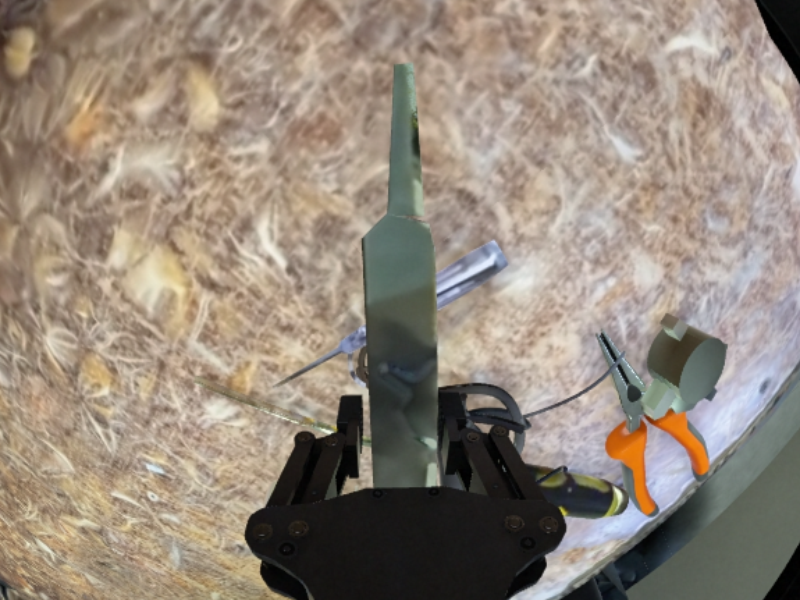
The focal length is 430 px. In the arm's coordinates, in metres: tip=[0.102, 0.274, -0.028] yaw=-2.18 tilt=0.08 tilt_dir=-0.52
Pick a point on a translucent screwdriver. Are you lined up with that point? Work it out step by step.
Translucent screwdriver: at (483, 270)
Spot straight below the gripper: (397, 361)
Error right in the image: about 0.037 m
Error up in the image: about 0.049 m
Image right, in the arm's axes = (cos(yaw), sin(yaw)) = (cos(-2.18), sin(-2.18)) = (-0.572, -0.820)
Image up, in the arm's axes = (-sin(yaw), cos(yaw)) = (0.820, -0.572)
Move = error right * image right + error up * image up = 0.037 * (-0.572, -0.820) + 0.049 * (0.820, -0.572) = (0.019, -0.058) m
New position = tip + move = (0.102, 0.274) + (0.019, -0.058) = (0.121, 0.216) m
Distance to move = sqrt(0.019^2 + (-0.058)^2) = 0.061 m
Lined up (within 0.02 m)? 0.061 >= 0.02, so no
